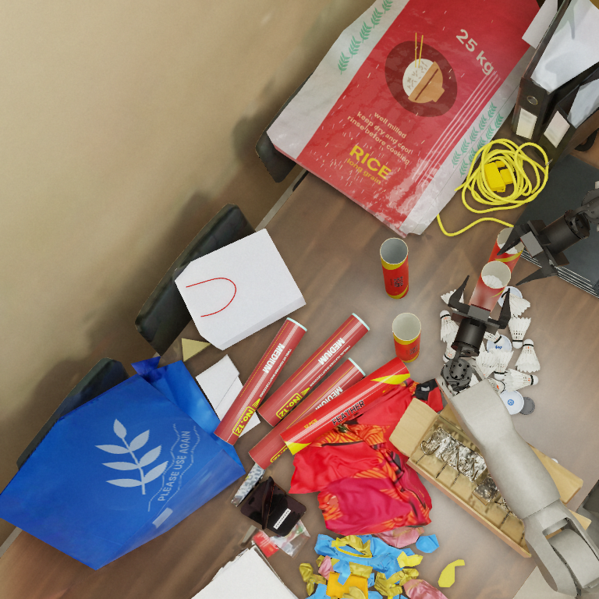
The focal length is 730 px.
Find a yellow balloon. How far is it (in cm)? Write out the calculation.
Position in the image: (350, 554)
Edges: (316, 543), (371, 557)
Span in the image = √((371 - 316)² + (557 - 543)²) = 57 px
Real span ≈ 13.4 cm
Depth = focal length · real span / span in the image = 730 · 13.4 / 57 = 171.6 cm
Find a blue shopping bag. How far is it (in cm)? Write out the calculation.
Position in the image: (161, 447)
Edges: (31, 534), (208, 403)
Span in the image = √((208 - 31)² + (534 - 403)²) = 220 px
Real span ≈ 50.5 cm
Depth = focal length · real span / span in the image = 730 · 50.5 / 220 = 167.6 cm
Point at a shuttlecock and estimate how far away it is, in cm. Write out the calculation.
Position in the image: (518, 324)
Edges: (518, 348), (519, 318)
Span in the image = √((519 - 518)² + (348 - 318)²) = 30 px
Real span ≈ 7.6 cm
Depth = focal length · real span / span in the image = 730 · 7.6 / 30 = 184.9 cm
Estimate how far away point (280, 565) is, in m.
1.749
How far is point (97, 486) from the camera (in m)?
1.661
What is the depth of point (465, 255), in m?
1.847
